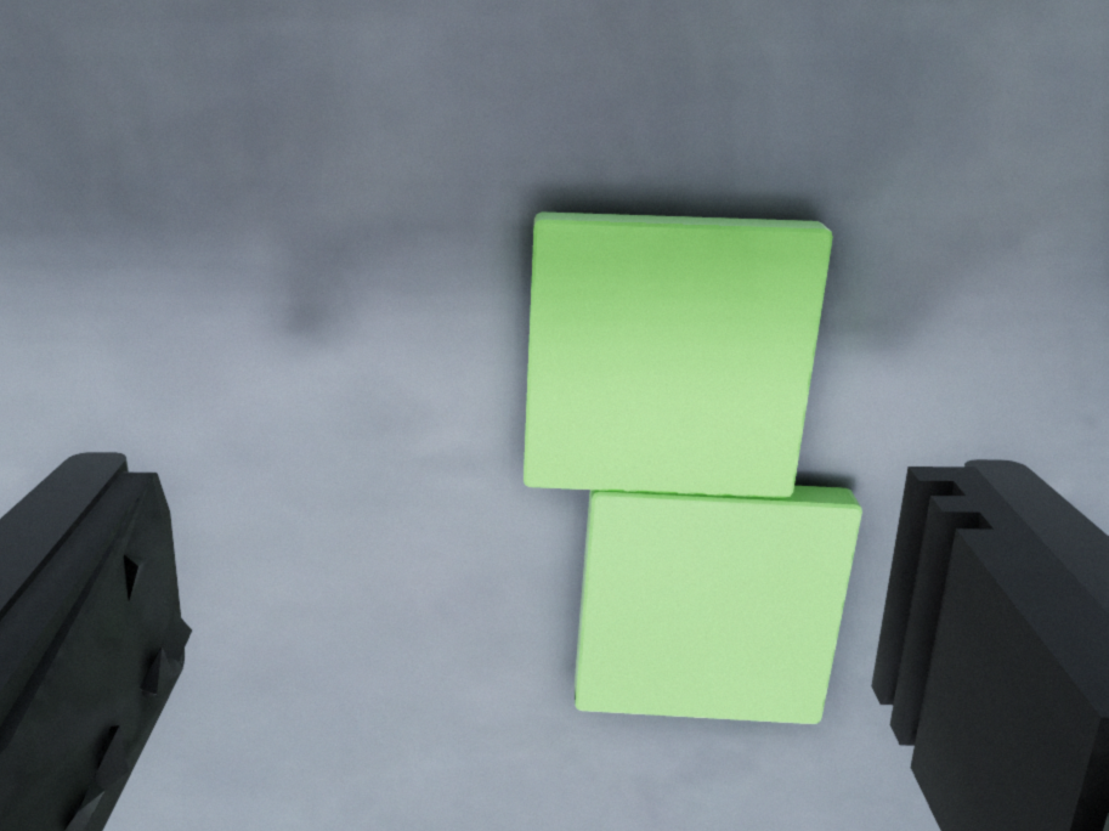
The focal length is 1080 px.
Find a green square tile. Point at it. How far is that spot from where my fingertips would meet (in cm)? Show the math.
Where the fingertips would meet: at (538, 573), depth: about 6.9 cm
Green square tile: at (640, 362), depth: about 10.0 cm
Forward = object depth - fingertip depth = 10.0 - 6.9 = 3.1 cm
Right of the fingertips: about 1.1 cm
Down from the fingertips: about -1.6 cm
Total distance = sqrt(forward^2 + right^2 + down^2) = sqrt(3.1^2 + 1.1^2 + (-1.6)^2) = 3.7 cm
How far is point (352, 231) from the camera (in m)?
0.101
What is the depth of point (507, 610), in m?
0.117
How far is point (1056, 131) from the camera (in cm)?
9.4
